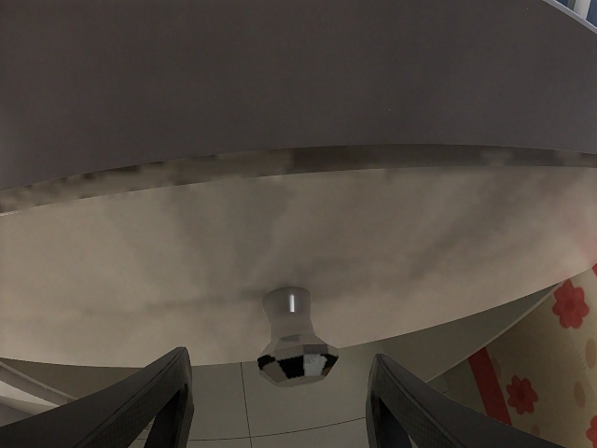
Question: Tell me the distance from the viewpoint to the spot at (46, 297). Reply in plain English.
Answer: I'd estimate 8.3 centimeters.

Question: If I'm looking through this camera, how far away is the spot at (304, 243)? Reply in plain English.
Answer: The spot at (304, 243) sits about 8.3 centimeters away.

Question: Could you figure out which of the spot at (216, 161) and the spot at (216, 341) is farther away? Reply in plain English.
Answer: That's the spot at (216, 341).

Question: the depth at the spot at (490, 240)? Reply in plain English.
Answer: Somewhere near 10.4 centimeters.

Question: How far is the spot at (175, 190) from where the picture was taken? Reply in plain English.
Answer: That's 6.1 centimeters.

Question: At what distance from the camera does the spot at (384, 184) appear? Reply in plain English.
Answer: The spot at (384, 184) sits about 7.1 centimeters away.

